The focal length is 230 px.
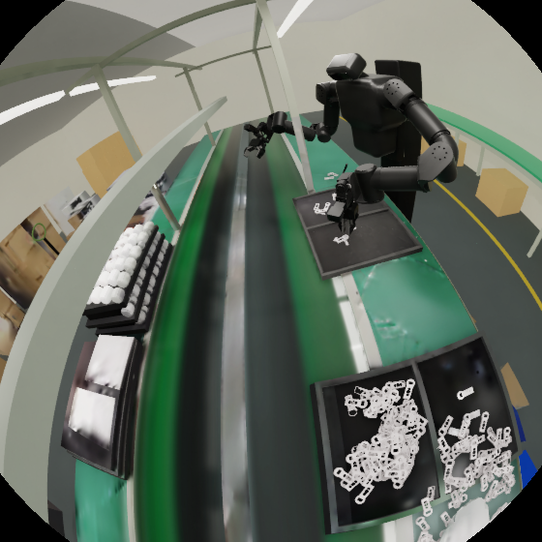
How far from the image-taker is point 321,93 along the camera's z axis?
84.5 cm

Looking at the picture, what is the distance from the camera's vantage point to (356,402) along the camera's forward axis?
50.5 cm

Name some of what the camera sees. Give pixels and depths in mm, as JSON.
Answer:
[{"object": "white perforated slabs", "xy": [394, 432], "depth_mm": 411}]

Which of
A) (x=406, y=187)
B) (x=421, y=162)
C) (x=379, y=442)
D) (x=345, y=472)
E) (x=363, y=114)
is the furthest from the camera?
(x=363, y=114)

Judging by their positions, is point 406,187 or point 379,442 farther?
point 406,187

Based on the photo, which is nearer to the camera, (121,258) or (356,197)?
(356,197)

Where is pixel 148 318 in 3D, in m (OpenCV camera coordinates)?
(-0.512, 0.202, 0.866)

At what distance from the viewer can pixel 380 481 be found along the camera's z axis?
1.135 feet

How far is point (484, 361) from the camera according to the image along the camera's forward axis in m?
0.440

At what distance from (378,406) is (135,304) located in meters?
0.912

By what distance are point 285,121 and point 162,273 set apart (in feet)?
3.341

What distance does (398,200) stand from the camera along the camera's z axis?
108.6cm

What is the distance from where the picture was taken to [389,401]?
0.468m

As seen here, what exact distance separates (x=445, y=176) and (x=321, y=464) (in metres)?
0.815

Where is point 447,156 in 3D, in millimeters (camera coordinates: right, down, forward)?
(450, -289, 419)

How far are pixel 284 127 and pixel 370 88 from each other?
1.838 ft

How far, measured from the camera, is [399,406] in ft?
1.491

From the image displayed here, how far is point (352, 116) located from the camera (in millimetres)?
785
